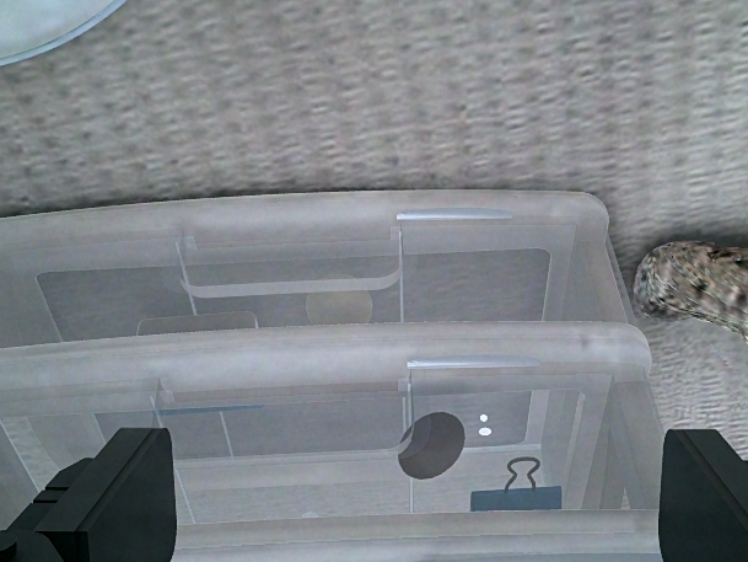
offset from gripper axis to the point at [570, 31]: 4 cm right, then 8 cm up.
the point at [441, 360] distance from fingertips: 11 cm.
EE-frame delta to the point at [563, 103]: 4 cm right, then 5 cm up, then 15 cm forward.
